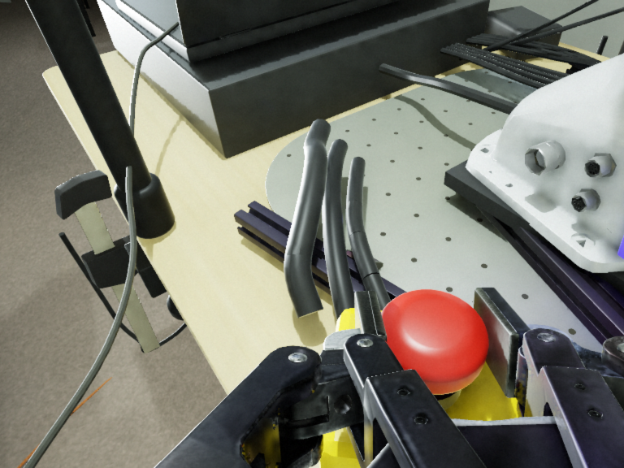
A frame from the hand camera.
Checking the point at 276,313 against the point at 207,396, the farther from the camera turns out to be the point at 207,396.
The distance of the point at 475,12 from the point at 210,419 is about 665 mm.
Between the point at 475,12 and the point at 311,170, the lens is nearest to the point at 311,170.
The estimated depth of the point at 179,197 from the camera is 477 mm.
